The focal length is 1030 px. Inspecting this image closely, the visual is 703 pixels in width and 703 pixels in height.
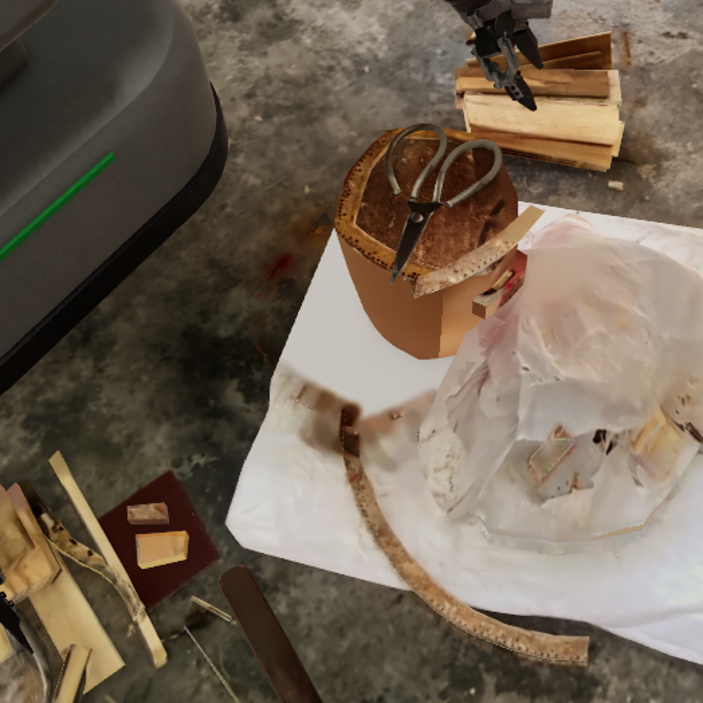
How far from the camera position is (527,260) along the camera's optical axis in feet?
3.483

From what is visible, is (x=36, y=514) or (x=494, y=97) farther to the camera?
(x=494, y=97)

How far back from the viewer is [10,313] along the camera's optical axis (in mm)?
1060

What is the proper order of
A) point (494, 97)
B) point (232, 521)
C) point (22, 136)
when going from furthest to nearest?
point (494, 97) > point (232, 521) > point (22, 136)

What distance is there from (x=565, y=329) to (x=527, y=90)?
0.991ft

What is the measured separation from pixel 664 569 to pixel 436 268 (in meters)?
0.377

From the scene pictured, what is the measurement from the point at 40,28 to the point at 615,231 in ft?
2.231

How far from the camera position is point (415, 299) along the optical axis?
3.277 ft

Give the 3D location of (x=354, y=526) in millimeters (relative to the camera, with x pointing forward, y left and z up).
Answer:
(1067, -4, -182)

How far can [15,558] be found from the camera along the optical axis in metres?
1.045

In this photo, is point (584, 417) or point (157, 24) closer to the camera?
point (584, 417)

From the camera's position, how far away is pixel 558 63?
1.323 m

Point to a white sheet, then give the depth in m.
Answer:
[683,596], 1.004 m

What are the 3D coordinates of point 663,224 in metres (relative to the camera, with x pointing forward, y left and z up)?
(1.223, -0.371, 0.151)

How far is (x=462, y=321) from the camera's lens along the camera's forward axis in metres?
1.056

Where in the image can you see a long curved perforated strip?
(470,621)

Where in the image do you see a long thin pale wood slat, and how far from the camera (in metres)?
(57,459), 1.129 metres

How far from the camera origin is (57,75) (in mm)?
1049

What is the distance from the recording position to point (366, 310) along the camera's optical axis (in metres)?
1.129

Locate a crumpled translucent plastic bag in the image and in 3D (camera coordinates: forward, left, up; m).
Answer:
[592, 319], at (1.045, -0.245, 0.032)
